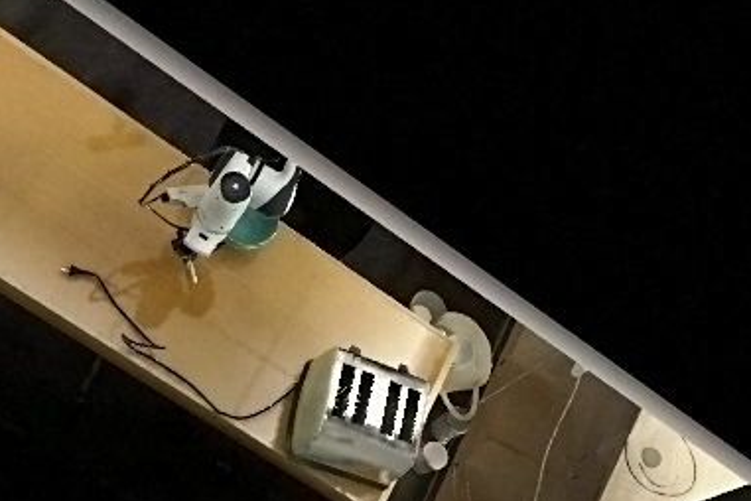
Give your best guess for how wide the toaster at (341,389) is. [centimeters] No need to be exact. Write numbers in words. Thirty-three centimetres
